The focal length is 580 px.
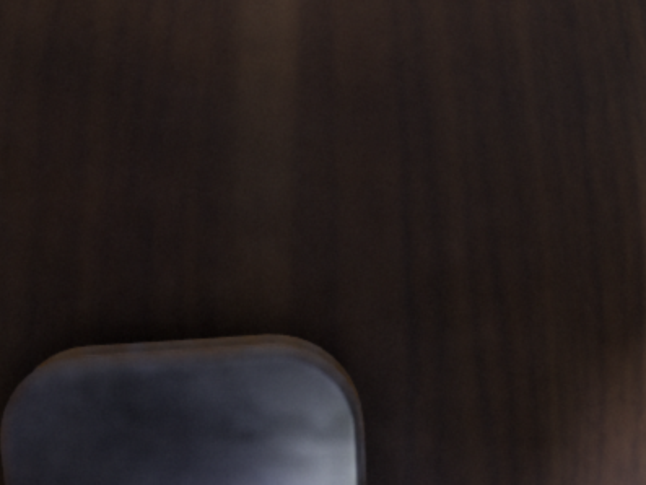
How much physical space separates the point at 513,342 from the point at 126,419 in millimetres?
79

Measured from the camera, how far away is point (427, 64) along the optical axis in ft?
0.41

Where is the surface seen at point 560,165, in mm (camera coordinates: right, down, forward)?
(55, -18, 127)

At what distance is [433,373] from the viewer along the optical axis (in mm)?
115

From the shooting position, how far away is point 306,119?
0.12m

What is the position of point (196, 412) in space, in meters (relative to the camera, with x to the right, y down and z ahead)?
(-0.019, 0.026, 0.085)

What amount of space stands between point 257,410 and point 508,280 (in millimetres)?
63

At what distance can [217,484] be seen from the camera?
0.08 meters

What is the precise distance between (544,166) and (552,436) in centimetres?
5.9

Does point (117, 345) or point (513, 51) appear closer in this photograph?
point (117, 345)

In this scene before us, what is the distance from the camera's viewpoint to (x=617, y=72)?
13.4 cm

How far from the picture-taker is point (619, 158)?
13.0 centimetres

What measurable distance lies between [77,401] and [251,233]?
4.7 centimetres

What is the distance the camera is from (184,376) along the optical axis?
0.09 metres

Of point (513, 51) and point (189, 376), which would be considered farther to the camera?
point (513, 51)

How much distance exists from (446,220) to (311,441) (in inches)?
2.19

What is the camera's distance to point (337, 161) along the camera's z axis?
0.12 meters

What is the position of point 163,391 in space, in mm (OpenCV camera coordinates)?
(-24, 23, 85)

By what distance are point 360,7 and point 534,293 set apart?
0.07m

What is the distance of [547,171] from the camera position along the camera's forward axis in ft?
0.41
